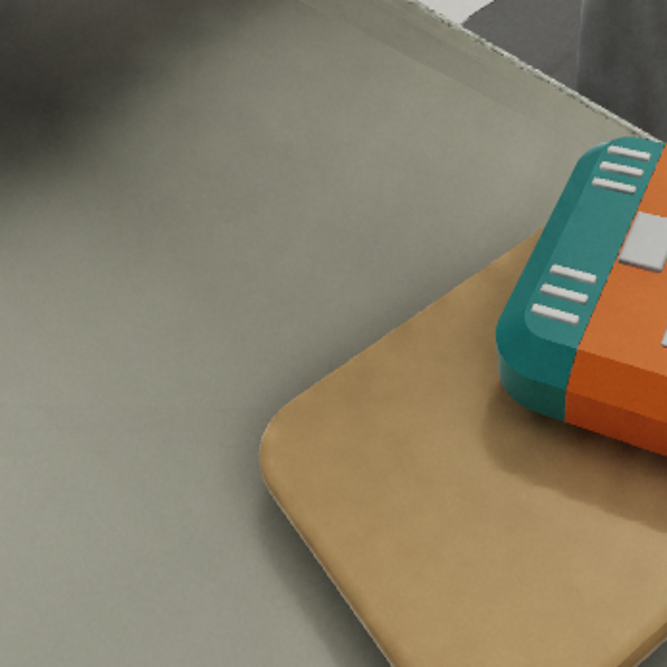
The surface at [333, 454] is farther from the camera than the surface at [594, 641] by 2.8 centimetres.
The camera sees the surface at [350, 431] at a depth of 15.1 centimetres.
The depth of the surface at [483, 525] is 13.5 centimetres.
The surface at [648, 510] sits 13.0 centimetres from the camera.
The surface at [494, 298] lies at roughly 16.2 centimetres from the camera.
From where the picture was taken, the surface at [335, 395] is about 15.6 centimetres away.
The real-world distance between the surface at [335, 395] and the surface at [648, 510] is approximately 6.0 centimetres.
